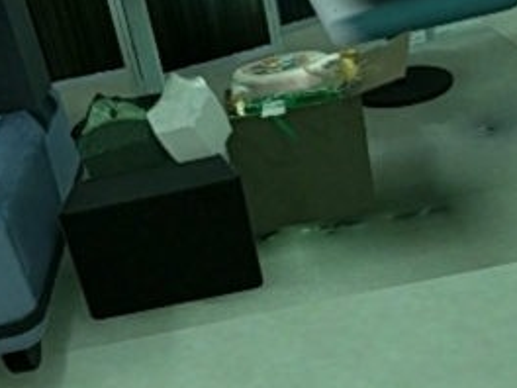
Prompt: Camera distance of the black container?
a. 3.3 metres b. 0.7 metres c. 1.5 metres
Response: c

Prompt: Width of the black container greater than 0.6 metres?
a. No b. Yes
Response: a

